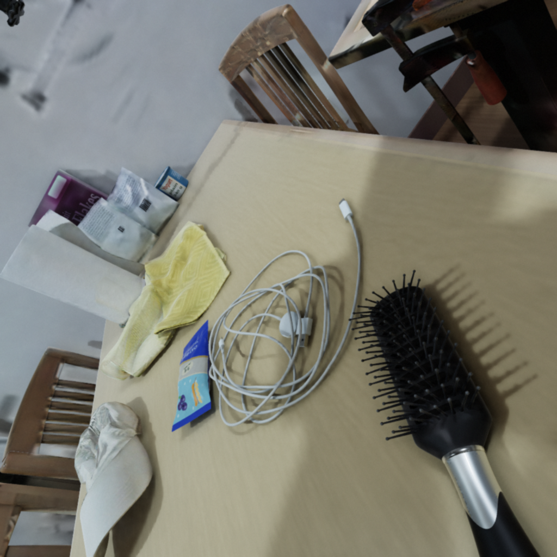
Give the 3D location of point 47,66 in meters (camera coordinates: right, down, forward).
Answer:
(-0.637, -0.585, 0.968)

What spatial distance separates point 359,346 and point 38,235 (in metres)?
0.788

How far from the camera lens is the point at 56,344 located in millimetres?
1267

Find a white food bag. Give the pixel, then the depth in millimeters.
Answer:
(131, 244), 1082 millimeters

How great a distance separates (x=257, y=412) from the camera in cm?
33.3

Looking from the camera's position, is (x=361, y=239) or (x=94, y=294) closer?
(x=361, y=239)

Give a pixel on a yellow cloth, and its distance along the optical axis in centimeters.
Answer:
[182,278], 68.4 centimeters

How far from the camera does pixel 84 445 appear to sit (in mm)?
594

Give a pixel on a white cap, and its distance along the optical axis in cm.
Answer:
(113, 477), 43.3 cm

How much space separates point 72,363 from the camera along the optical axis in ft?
3.937

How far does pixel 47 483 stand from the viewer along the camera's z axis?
123.4 cm

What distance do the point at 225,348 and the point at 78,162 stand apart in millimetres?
939

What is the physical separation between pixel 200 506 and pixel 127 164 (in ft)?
3.476

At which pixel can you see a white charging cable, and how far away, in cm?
[306,330], 33.8 cm

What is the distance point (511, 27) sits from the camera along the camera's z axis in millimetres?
455

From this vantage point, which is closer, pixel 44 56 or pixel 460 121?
pixel 460 121

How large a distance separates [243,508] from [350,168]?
37.2 cm

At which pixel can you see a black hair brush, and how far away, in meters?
[441, 418], 0.194 meters

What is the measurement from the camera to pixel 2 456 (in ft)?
4.454

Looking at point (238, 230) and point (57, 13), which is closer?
point (238, 230)

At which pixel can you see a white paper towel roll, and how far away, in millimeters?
(59,245), 804 millimeters

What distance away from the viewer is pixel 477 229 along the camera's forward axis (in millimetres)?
254

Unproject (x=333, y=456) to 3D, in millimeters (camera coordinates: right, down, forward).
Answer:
(41, 132, 261)
